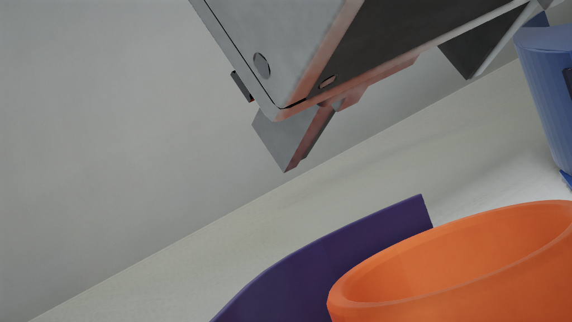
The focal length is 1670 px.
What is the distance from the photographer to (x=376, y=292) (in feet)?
1.530

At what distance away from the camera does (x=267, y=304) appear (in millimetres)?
464

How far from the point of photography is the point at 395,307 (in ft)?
1.360

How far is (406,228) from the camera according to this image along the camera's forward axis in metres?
0.493

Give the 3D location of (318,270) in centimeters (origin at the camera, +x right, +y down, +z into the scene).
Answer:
(0.9, 3.2, 48.2)

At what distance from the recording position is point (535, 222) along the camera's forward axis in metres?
0.463

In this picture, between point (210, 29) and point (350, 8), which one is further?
point (210, 29)

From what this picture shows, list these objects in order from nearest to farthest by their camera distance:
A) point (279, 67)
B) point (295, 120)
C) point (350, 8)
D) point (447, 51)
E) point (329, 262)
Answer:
point (350, 8)
point (279, 67)
point (295, 120)
point (447, 51)
point (329, 262)

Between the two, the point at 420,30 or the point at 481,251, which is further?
the point at 481,251

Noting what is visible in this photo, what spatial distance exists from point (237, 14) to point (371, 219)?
0.183 meters

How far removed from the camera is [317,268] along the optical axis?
48.2 centimetres

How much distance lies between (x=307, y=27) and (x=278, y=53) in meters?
0.014

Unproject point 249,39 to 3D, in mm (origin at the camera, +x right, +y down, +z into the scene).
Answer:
(-7, -23, 316)

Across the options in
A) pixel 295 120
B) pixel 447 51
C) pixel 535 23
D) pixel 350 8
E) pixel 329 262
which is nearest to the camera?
pixel 350 8

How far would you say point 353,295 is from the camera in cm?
45.5

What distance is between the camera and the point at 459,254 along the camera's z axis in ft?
1.562

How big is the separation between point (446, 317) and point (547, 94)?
0.276m

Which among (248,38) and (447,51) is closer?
(248,38)

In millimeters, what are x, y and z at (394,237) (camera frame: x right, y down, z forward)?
(32, 23, 492)

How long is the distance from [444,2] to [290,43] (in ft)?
0.111

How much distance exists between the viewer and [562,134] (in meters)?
0.671
